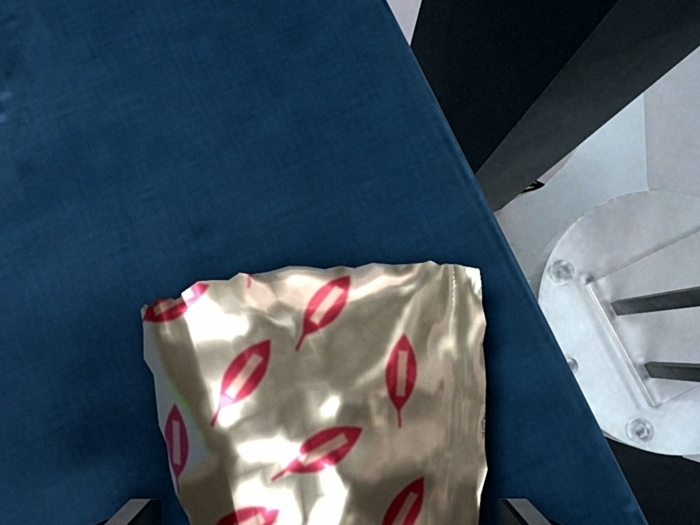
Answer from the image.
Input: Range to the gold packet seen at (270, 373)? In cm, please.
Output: Estimated at 11.8 cm.
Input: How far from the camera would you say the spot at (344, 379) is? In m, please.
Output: Around 0.120 m.
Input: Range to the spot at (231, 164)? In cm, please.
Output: Estimated at 16.3 cm.
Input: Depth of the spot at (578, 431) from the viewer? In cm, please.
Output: It's about 15.4 cm away.
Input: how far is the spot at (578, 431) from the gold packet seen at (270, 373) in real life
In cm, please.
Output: I get 9.4 cm.
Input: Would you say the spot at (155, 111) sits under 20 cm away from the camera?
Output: yes
